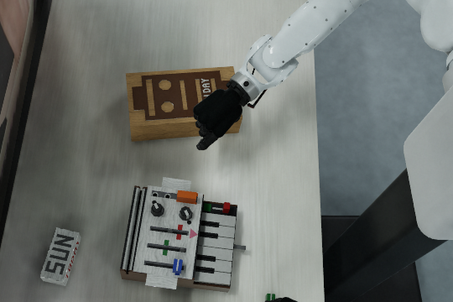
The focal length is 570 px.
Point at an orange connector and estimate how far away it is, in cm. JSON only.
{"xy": [192, 196], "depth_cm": 124.0}
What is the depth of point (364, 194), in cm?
220.7
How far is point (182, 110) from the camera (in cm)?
136.1
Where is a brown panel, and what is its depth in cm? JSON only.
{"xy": [205, 90], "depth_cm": 139.0}
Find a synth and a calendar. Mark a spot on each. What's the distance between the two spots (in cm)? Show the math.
Synth: pixel (210, 241), depth ≈ 125.9 cm
Calendar: pixel (66, 254), depth ≈ 123.4 cm
Difference across the image ≈ 31.1 cm
Depth difference = 125.9 − 123.4 = 2.5 cm
Distance = √(difference across the image² + depth difference²) = √(31.1² + 2.5²) = 31.2 cm
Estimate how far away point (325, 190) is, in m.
2.20
